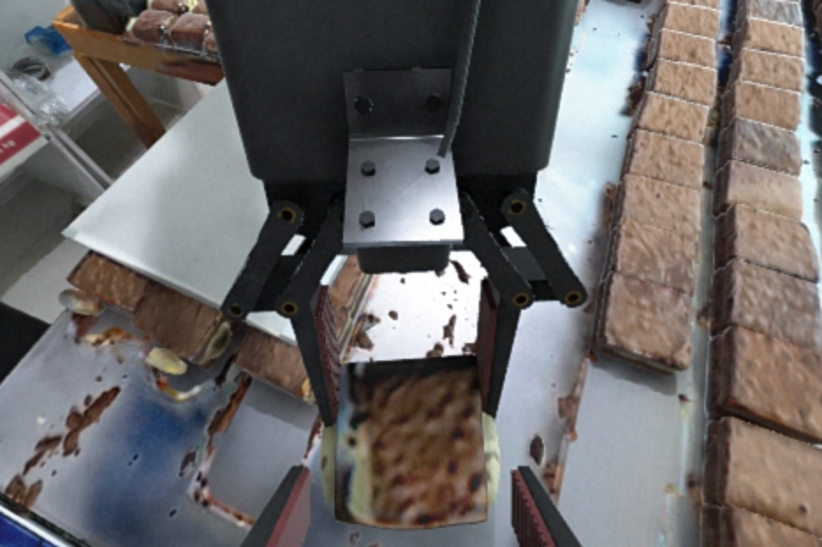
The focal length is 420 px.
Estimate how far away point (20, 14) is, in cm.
130.0
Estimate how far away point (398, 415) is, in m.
0.192
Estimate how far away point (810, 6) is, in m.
0.529
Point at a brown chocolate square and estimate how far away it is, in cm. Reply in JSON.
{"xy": [421, 456], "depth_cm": 18.4}
